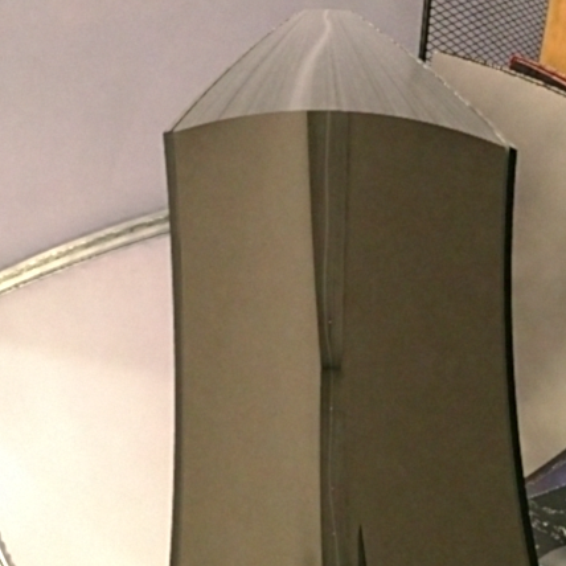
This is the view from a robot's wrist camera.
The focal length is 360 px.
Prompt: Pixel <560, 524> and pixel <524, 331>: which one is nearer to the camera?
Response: pixel <524, 331>

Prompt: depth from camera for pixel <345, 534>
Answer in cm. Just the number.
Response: 16.7

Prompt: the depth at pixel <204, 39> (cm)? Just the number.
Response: 24.4

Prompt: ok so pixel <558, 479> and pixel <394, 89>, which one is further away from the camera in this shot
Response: pixel <558, 479>

